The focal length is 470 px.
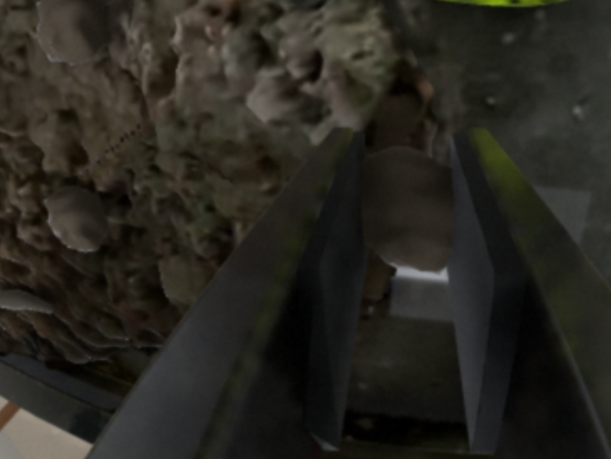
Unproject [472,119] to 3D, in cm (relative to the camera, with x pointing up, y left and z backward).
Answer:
(3.0, -4.6, -12.2)

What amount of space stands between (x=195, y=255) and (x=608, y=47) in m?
0.14

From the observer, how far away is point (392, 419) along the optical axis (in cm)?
18.3

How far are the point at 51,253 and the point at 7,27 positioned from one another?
0.288 feet

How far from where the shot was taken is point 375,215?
0.277 feet

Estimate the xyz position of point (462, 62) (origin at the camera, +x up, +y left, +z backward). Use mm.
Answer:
(45, -42, -116)

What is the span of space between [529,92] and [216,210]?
0.10 meters

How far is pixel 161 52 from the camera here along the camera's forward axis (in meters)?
0.13

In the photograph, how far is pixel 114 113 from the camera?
14.0 cm

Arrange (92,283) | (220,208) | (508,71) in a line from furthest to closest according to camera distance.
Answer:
(92,283) → (220,208) → (508,71)

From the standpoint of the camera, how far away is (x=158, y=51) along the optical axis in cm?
12.8

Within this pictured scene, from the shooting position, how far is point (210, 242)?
153mm

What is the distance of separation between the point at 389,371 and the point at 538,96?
11.2 centimetres

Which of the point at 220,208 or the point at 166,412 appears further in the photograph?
the point at 220,208

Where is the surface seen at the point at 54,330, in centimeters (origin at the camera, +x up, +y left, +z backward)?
(-5.1, 12.2, -20.3)

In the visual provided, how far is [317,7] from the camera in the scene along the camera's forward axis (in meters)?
0.12

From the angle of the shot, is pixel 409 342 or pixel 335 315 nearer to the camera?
pixel 335 315

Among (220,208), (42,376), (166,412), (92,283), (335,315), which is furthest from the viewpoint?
(42,376)

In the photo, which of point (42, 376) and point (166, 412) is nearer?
point (166, 412)

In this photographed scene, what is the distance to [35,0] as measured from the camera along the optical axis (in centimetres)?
12.8

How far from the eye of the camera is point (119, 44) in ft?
0.43

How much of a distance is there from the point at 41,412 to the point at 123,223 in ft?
0.55

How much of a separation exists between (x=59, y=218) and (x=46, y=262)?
0.132ft
